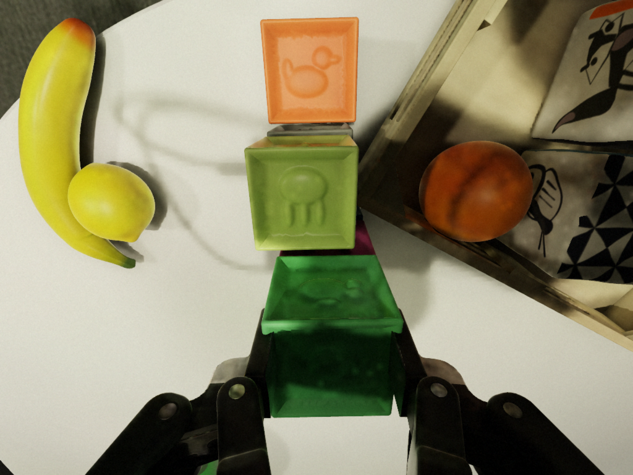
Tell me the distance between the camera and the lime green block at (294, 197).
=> ~15.2 centimetres
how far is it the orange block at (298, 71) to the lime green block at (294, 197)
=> ~8.1 centimetres
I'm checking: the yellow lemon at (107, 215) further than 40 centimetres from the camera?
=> No
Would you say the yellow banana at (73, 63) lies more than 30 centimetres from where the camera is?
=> No
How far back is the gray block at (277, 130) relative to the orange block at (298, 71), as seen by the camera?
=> ~3.4 centimetres
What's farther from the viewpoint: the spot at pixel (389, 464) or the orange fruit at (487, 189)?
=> The spot at pixel (389, 464)
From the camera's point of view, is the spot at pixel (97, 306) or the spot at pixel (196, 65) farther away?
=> The spot at pixel (97, 306)
